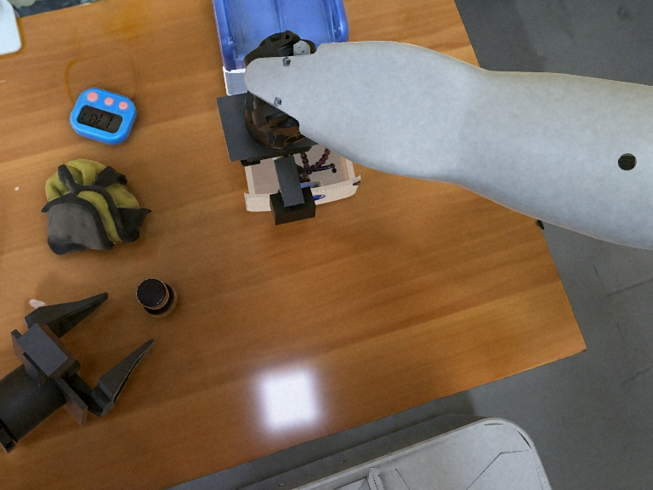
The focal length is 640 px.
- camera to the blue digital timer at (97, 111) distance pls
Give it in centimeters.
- 75.9 centimeters
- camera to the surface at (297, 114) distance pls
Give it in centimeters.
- 48.0 centimeters
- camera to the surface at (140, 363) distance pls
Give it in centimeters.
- 70.9 centimeters
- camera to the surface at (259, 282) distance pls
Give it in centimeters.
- 74.1 centimeters
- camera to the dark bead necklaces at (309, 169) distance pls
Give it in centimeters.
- 75.9 centimeters
